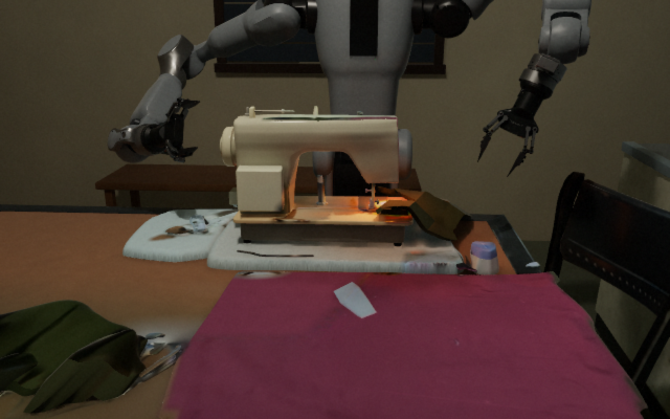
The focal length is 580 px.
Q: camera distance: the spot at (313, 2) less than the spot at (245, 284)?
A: no
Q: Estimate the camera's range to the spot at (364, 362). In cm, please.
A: about 85.5 centimetres
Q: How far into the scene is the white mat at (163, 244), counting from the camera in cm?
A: about 125.8 centimetres
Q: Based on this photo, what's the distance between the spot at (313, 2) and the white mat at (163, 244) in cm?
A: about 71.8 centimetres
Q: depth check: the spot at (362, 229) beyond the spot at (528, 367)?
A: yes
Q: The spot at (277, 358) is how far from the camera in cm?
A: about 86.5 centimetres
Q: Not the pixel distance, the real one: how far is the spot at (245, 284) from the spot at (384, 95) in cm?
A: about 66.7 centimetres
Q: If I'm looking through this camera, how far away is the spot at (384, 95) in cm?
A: about 151.1 centimetres
